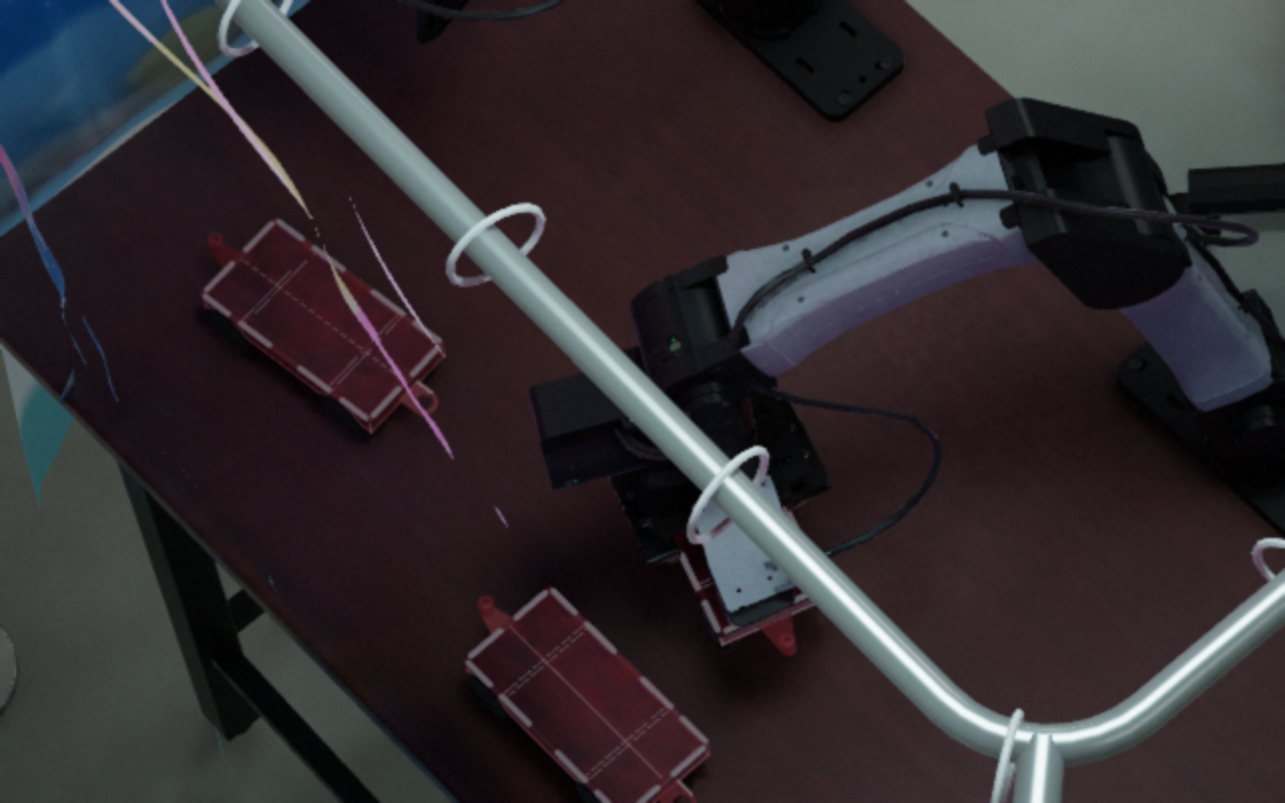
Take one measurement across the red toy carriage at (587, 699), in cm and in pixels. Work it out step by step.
True size ≈ 7.7 cm
Endpoints: (542, 746), (626, 660)
Apparent size = sqrt((626 - 542)^2 + (746 - 660)^2) = 120 px
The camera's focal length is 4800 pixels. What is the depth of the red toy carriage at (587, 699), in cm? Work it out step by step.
Depth = focal length * true size / apparent size = 4800 * 7.7 / 120 = 308.0 cm
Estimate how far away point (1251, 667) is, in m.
3.009
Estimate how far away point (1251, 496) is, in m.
3.051
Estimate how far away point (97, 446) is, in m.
3.952
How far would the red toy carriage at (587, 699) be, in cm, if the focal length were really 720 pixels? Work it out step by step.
Depth = focal length * true size / apparent size = 720 * 7.7 / 120 = 46.2 cm
